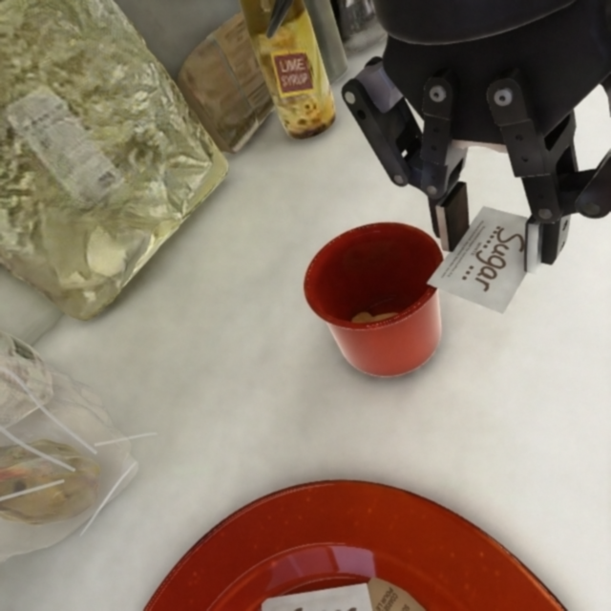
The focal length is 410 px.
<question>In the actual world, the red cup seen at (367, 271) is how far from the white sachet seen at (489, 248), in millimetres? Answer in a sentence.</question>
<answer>As the crow flies, the red cup seen at (367, 271) to the white sachet seen at (489, 248) is 109 mm.</answer>
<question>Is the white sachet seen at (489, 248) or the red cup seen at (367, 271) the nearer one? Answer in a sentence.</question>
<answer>Between the white sachet seen at (489, 248) and the red cup seen at (367, 271), the one closer to the camera is the white sachet.</answer>
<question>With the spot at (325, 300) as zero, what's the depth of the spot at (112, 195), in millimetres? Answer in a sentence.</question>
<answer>The distance from the camera to the spot at (112, 195) minus the distance to the spot at (325, 300) comes out to 152 mm.</answer>
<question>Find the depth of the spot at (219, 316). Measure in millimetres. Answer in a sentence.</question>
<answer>The picture puts the spot at (219, 316) at a depth of 404 mm.</answer>
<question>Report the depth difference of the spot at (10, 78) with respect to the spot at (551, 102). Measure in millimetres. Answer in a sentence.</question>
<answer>The range offset of the spot at (10, 78) beyond the spot at (551, 102) is 232 mm.</answer>
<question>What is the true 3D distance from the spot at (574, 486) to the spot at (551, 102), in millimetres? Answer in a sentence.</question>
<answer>Taking depth into account, the spot at (574, 486) and the spot at (551, 102) are 201 mm apart.</answer>
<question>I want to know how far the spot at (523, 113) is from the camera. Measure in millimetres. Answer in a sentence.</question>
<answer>The estimated depth of the spot at (523, 113) from the camera is 144 mm.</answer>
